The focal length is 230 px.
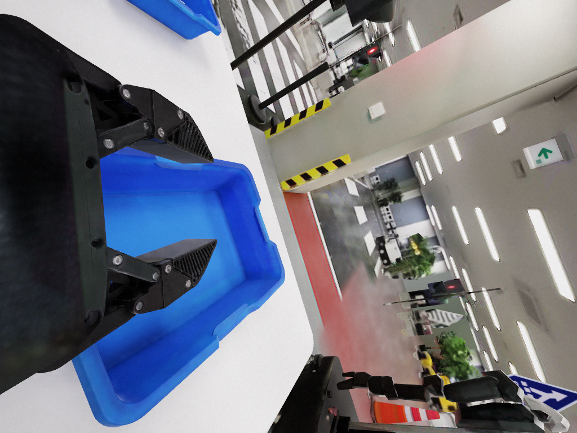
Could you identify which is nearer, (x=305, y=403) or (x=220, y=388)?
(x=220, y=388)

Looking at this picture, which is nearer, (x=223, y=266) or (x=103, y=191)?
(x=103, y=191)

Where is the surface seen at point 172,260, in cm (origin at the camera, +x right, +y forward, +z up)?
(-6.4, 13.0, -2.4)

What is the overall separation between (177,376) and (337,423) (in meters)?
1.734

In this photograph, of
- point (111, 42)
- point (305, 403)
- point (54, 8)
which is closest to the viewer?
point (54, 8)

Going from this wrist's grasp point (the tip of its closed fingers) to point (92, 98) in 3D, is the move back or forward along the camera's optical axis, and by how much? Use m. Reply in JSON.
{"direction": "back", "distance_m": 0.098}

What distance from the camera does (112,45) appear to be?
1.183ft

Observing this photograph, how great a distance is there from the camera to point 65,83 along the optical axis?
62 millimetres

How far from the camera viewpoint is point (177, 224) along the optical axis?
361 mm

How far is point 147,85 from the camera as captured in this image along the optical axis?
0.397 metres

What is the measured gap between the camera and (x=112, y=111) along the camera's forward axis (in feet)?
0.349

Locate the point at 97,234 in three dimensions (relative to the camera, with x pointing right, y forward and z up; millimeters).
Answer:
(-57, 70, -5)

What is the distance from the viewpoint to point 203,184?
401mm

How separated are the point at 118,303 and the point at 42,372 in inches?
1.33

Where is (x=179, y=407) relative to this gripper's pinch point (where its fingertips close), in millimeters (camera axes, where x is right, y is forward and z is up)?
(-62, 90, -245)

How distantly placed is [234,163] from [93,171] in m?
0.352

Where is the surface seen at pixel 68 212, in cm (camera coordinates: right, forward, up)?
(-5.9, 6.2, 0.1)

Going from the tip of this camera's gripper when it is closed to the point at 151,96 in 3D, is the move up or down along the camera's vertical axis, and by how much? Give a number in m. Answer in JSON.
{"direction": "up", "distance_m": 0.046}

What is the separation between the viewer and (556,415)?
1.149 m

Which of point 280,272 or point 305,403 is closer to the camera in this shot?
point 280,272

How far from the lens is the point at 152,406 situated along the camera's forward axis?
19.2cm

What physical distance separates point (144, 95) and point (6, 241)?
86 millimetres

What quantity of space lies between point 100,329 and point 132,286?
26mm

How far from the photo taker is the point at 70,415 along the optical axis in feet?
0.672

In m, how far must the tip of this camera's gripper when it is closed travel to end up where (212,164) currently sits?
0.182

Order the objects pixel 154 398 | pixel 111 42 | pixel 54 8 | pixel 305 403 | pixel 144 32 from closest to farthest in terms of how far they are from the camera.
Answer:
pixel 154 398 → pixel 54 8 → pixel 111 42 → pixel 144 32 → pixel 305 403

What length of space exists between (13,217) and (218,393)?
0.385m
